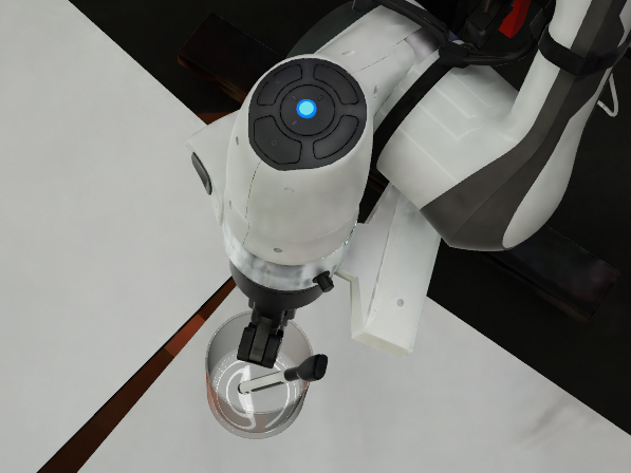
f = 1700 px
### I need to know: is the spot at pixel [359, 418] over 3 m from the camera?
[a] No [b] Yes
[a] No

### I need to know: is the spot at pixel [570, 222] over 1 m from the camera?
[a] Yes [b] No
[a] Yes

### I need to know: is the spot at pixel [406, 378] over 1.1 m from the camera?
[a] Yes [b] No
[a] Yes

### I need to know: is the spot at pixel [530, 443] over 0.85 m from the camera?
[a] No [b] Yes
[b] Yes

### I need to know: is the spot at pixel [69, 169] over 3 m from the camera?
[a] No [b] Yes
[a] No

